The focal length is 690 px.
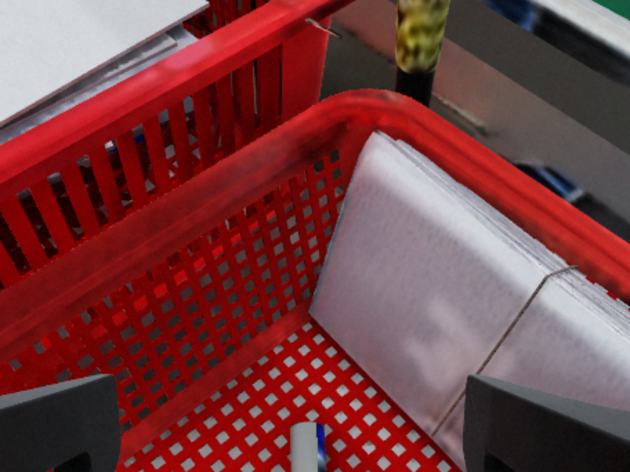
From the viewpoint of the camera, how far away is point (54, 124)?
0.626ft

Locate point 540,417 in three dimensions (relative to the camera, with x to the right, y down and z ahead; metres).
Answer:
(0.026, 0.021, 0.079)

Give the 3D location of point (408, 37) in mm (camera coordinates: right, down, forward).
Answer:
(36, -77, 269)

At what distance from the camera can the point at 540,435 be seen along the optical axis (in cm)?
8.0

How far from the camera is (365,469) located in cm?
26.3

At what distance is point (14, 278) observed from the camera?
229 millimetres

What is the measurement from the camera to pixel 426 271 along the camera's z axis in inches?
9.92

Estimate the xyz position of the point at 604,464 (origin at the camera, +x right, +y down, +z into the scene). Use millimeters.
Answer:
(27, 21, 64)

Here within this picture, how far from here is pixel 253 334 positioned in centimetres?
28.2

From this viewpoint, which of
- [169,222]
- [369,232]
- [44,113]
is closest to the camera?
[44,113]

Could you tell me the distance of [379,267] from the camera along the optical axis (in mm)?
268

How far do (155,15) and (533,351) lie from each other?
0.538ft

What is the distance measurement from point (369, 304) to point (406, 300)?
0.062 ft

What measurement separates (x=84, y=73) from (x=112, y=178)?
0.124ft

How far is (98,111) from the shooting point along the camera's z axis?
7.64 inches

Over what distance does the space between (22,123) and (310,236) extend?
11.5 centimetres

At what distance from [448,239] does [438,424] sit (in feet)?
0.230

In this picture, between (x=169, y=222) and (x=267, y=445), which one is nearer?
(x=169, y=222)

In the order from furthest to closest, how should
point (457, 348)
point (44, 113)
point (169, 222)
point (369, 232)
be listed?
point (369, 232)
point (457, 348)
point (169, 222)
point (44, 113)

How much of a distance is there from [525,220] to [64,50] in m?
0.158

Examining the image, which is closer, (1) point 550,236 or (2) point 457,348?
(1) point 550,236

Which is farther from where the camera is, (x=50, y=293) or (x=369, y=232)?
(x=369, y=232)

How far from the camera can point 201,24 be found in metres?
0.307
